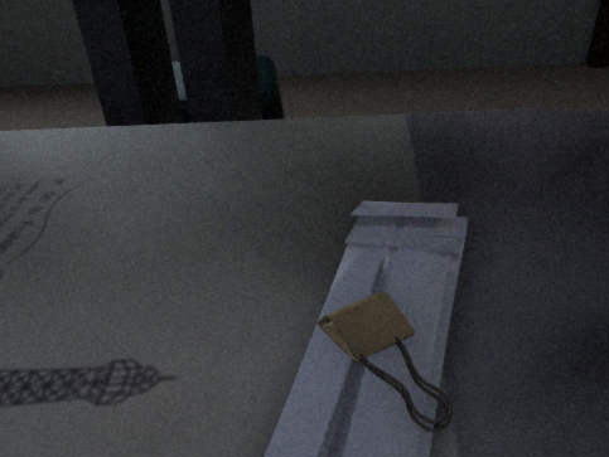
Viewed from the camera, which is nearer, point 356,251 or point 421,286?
point 421,286

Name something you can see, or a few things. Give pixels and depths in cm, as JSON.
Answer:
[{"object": "gold binder clip", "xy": [346, 327], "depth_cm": 21.1}]

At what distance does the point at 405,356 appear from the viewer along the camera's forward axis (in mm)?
206

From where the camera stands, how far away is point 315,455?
17.4cm

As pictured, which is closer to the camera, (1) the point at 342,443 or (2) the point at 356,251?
(1) the point at 342,443

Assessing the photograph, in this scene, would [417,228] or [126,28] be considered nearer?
[417,228]

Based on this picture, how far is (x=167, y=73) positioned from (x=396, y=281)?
435 mm

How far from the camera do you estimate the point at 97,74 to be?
1.786 feet

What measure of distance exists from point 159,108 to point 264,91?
0.636 m

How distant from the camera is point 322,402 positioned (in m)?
0.192

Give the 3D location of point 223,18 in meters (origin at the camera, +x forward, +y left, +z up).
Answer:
(0.489, 0.068, 0.179)

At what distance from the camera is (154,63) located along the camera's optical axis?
1.861 feet

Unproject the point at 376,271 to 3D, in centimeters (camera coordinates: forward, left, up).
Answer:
(25.0, -3.1, -1.9)

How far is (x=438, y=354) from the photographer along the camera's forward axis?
218mm

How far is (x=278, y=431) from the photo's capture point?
187mm

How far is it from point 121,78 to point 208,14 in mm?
115

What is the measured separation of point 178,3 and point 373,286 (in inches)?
13.84

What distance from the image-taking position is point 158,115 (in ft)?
1.917
